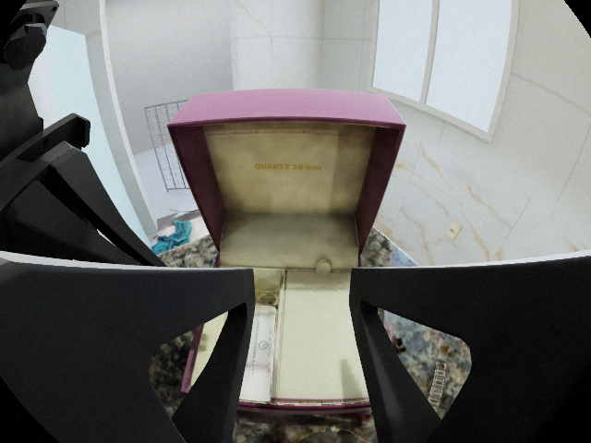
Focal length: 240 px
> closest to cam between point [293, 163] and point [70, 148]?
Looks like point [70, 148].
> I'm trying to figure out if point [436, 14] or point [88, 196] is closer to the camera. Which?
Point [88, 196] is closest.
> Give the depth of point [208, 214] relative to the camera.
Its depth is about 150 mm.
